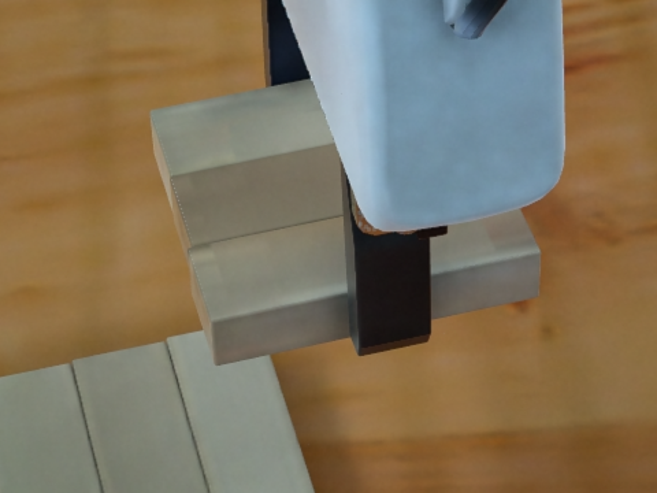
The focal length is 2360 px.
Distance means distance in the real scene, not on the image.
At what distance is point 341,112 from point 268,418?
6.92 inches

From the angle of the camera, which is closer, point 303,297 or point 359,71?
point 359,71

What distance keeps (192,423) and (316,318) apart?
71mm

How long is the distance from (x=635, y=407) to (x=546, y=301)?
0.139ft

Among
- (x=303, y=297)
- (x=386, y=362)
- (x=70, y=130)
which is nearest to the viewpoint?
(x=303, y=297)

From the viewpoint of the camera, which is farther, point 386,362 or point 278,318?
point 386,362

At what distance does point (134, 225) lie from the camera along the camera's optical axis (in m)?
0.65

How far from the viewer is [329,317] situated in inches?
20.34

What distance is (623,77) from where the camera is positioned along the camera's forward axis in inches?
26.96

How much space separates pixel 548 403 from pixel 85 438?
0.12 meters

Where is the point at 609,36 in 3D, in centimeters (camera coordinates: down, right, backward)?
(-6.2, 8.3, -69.8)

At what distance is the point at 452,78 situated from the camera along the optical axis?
38.8cm

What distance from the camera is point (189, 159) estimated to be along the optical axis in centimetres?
54.5

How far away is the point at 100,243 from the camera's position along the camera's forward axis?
64.1cm

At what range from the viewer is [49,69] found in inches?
27.30

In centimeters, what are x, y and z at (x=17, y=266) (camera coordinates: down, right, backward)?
(0.5, -8.4, -63.5)

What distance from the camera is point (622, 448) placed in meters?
0.58

